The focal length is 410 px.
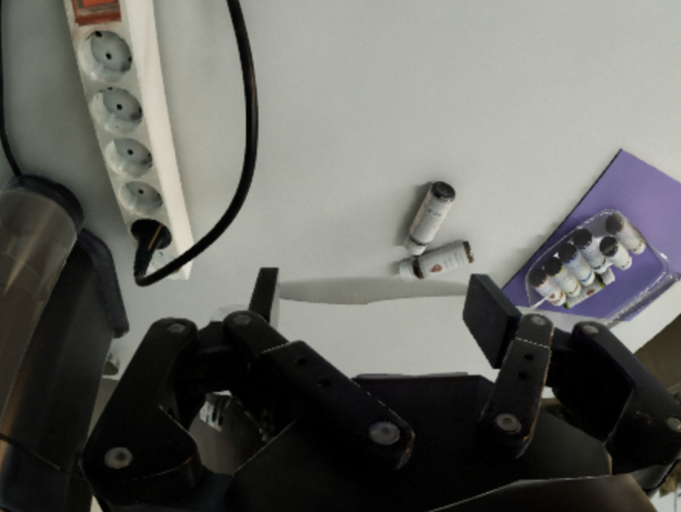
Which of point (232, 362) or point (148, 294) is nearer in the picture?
point (232, 362)

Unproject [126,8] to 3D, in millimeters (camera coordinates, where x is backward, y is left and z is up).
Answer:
(-188, 124, 146)

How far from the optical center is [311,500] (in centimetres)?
6.3

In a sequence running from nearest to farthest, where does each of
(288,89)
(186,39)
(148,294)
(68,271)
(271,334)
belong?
(271,334)
(186,39)
(288,89)
(68,271)
(148,294)

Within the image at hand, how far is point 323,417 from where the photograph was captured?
0.076 meters

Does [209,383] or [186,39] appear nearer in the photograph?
[209,383]

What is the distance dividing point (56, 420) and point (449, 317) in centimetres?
49.2

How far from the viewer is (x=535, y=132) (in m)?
0.317

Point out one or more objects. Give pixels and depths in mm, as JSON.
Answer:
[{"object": "purple mat", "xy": [634, 191], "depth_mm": 365}, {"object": "white power strip", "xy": [106, 0], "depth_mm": 182}]

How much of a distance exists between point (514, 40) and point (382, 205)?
18.8 centimetres

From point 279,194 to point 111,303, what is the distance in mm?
308

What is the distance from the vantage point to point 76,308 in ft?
1.223

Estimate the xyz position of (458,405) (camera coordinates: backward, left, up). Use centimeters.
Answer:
(-8.8, -2.7, -3.4)

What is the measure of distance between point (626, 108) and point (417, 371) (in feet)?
1.688

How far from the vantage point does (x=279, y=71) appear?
273mm

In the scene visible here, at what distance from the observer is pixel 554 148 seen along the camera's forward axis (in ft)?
1.080

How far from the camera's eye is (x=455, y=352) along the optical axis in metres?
0.624

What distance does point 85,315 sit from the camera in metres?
0.403
